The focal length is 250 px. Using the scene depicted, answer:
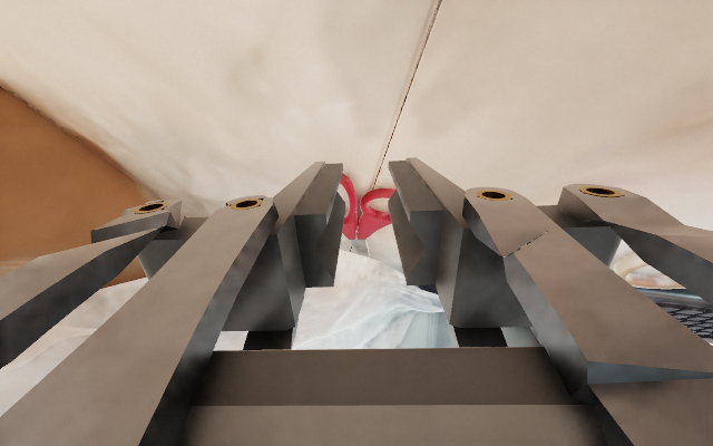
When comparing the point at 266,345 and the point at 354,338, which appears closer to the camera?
the point at 266,345

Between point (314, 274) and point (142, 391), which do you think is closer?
point (142, 391)

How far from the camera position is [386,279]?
28.1cm

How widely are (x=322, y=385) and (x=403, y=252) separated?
0.181 feet

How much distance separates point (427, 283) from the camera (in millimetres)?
66

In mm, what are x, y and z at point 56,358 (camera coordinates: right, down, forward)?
(-199, 90, 169)

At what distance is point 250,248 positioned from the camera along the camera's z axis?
0.120 ft

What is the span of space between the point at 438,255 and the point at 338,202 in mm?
54

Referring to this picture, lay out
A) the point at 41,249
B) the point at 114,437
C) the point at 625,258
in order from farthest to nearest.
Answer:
1. the point at 625,258
2. the point at 41,249
3. the point at 114,437

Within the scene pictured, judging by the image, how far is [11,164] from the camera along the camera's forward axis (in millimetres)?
156

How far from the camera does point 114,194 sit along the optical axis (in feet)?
0.681

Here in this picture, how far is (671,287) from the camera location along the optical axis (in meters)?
0.242

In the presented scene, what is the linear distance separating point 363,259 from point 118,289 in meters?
0.195

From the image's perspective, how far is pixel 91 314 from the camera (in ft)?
0.559

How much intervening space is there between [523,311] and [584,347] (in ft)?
0.131

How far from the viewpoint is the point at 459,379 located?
0.071ft

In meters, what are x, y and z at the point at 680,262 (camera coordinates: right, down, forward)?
(0.038, 0.005, 0.030)
